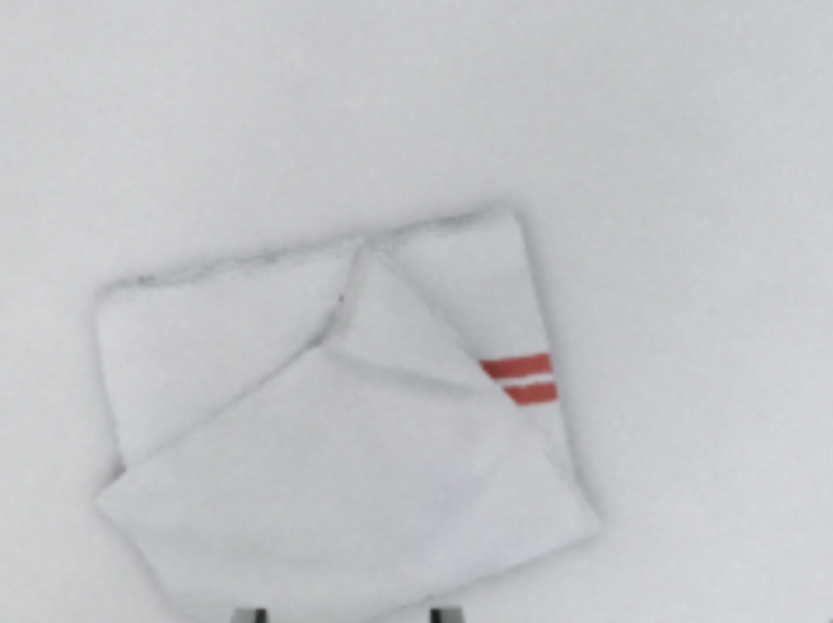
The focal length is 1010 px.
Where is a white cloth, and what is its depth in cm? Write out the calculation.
Location: (295, 390)
Opposite edges: (98, 494), (552, 371)
Size in the image = sqrt((552 - 98)^2 + (494 - 371)^2) = 470 px
Physical size ≈ 23.4 cm
Depth = focal length * physical size / size in the image = 1010 * 23.4 / 470 = 50.3 cm
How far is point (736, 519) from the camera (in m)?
0.505
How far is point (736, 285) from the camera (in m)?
0.505
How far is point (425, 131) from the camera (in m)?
0.499
